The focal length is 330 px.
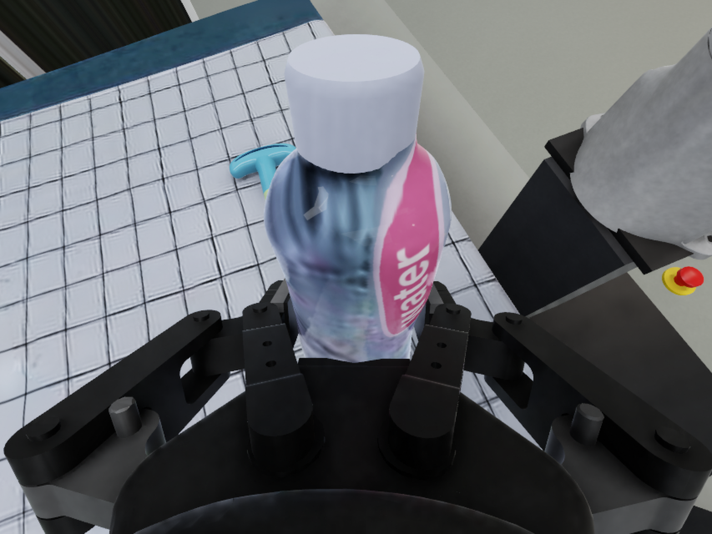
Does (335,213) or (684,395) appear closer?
(335,213)

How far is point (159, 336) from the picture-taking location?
0.099 m

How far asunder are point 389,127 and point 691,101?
30.5 centimetres

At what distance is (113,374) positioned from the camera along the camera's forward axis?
8.3 cm

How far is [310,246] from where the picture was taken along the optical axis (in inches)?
3.21

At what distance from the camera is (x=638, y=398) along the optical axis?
0.245ft

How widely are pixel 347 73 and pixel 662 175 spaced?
336 millimetres

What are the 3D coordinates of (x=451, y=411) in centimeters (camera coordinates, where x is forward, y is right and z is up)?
(6.1, 1.8, -2.7)

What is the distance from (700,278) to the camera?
64.5 centimetres

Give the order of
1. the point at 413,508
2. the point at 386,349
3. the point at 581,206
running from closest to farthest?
the point at 413,508, the point at 386,349, the point at 581,206

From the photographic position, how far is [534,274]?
46.9cm

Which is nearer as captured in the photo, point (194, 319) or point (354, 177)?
point (354, 177)

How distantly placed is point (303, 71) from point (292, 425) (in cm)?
6.8

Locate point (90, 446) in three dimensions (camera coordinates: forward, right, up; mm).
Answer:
(69, -56, -38)

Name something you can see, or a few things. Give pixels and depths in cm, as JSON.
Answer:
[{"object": "plastic water bottle", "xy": [381, 220], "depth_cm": 7.9}]

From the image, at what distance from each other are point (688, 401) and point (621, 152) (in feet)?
2.731

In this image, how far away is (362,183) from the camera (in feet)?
0.253

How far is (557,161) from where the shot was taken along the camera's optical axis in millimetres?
368
